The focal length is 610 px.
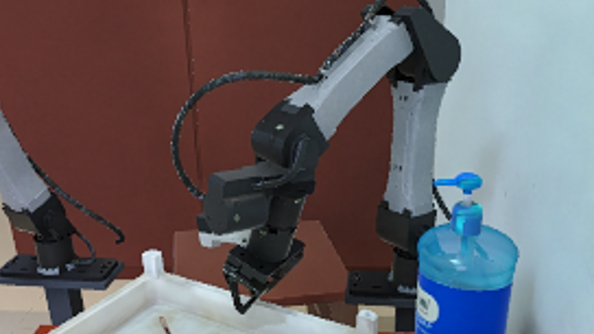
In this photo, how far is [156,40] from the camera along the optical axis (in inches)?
68.94

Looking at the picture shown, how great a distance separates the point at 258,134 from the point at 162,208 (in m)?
1.24

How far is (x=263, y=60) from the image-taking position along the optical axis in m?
1.76

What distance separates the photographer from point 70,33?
1.75 meters

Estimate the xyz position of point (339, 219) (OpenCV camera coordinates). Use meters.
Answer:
(0.135, 0.166, 1.905)

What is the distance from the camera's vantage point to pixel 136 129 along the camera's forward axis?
6.032ft

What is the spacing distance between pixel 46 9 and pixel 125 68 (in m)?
0.26

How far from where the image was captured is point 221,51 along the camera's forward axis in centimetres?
175.3

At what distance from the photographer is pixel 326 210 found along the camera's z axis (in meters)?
1.90

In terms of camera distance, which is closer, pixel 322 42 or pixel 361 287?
pixel 361 287

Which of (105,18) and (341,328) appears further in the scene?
(105,18)

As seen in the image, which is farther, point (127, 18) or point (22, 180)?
point (127, 18)

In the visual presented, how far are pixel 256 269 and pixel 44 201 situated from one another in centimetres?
43.1

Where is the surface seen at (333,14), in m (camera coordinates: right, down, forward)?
(0.099, -0.419, 1.708)

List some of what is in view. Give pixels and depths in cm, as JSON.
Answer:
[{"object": "blue pump bottle", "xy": [455, 315], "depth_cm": 70.2}]

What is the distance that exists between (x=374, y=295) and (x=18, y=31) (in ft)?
4.44

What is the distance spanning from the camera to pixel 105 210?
1929mm

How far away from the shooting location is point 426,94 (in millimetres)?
844
